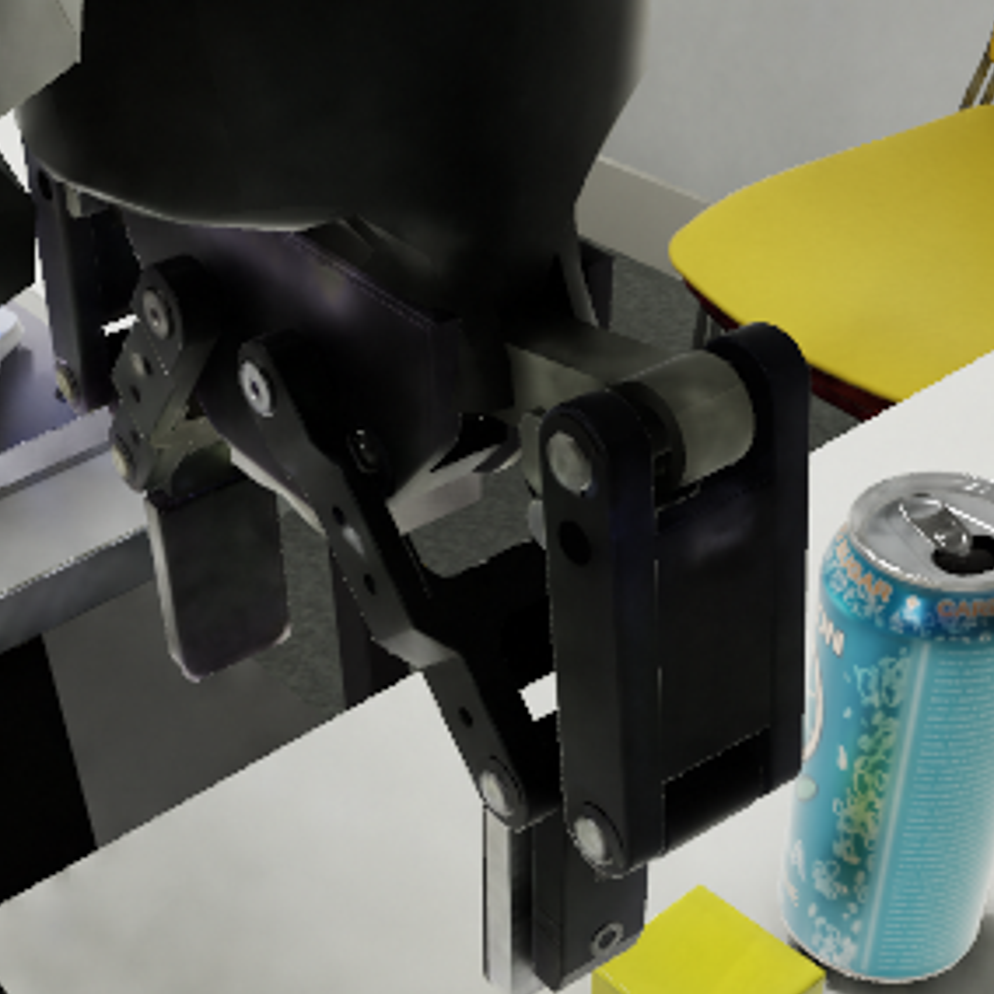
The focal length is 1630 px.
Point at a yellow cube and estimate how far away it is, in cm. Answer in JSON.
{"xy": [680, 992], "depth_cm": 48.5}
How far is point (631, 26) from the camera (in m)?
0.17
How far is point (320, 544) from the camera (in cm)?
201.1
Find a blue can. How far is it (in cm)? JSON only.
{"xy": [911, 680], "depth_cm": 45.2}
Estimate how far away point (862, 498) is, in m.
0.47
